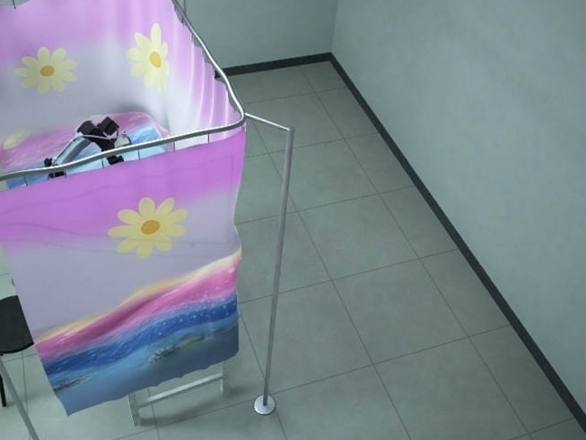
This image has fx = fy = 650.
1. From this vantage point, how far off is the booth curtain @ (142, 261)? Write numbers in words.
Two hundred twenty-five centimetres.
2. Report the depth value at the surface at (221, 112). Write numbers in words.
Two hundred thirty-four centimetres.
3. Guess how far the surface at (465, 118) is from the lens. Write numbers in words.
Three hundred eighty-five centimetres.
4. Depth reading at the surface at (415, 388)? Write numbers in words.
Three hundred fifty-two centimetres.
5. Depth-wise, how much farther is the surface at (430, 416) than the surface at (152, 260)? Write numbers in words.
One hundred fourteen centimetres.
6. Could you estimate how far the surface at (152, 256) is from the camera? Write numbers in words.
Two hundred twenty-six centimetres.
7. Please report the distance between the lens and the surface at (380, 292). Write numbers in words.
Three hundred ninety-three centimetres.
